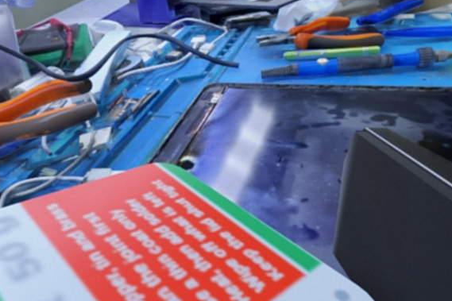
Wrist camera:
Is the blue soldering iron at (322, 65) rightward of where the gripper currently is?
yes
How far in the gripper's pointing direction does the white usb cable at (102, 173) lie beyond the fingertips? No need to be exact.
Around 18 centimetres to go.
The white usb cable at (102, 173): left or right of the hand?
Going by the photo, left.
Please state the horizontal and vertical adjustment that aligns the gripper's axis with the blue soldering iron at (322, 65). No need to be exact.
It's 15 centimetres right and 3 centimetres down in the gripper's frame.
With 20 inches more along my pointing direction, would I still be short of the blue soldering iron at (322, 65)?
no
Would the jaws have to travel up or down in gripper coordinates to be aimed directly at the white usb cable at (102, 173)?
Move the gripper down.
